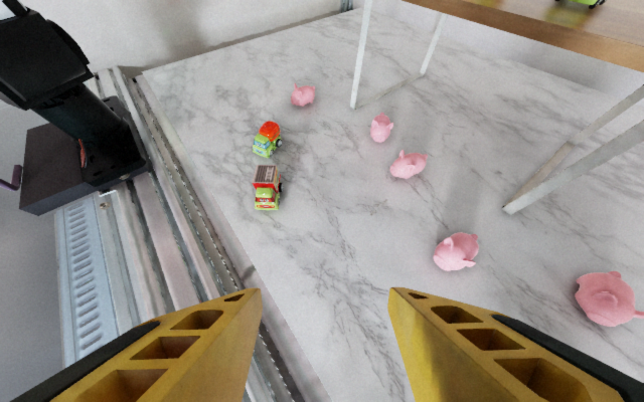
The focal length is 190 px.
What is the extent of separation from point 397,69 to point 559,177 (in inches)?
14.79

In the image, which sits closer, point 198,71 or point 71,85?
point 71,85

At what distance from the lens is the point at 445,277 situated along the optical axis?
0.668ft

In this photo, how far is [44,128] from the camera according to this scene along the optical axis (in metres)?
0.306

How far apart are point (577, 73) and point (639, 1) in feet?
1.096

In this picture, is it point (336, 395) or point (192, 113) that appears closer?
point (336, 395)

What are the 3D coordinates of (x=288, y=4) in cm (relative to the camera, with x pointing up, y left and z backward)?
(60.9, 10.4, -58.8)

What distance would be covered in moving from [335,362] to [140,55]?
0.748 m

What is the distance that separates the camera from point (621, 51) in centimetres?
12.9

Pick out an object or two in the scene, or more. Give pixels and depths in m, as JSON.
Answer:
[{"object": "pink toy", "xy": [610, 304], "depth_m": 0.169}]

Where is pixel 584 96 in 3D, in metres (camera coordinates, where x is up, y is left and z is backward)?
(0.203, -0.511, -0.370)

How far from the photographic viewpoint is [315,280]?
20.3 cm

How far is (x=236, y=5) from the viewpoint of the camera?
518 mm

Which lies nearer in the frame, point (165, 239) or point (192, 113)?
point (165, 239)

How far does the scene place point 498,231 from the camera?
0.754 ft

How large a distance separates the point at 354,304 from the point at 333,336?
1.36 inches

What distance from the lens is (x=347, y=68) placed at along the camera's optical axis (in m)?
0.437

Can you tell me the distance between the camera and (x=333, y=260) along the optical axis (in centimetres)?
21.4
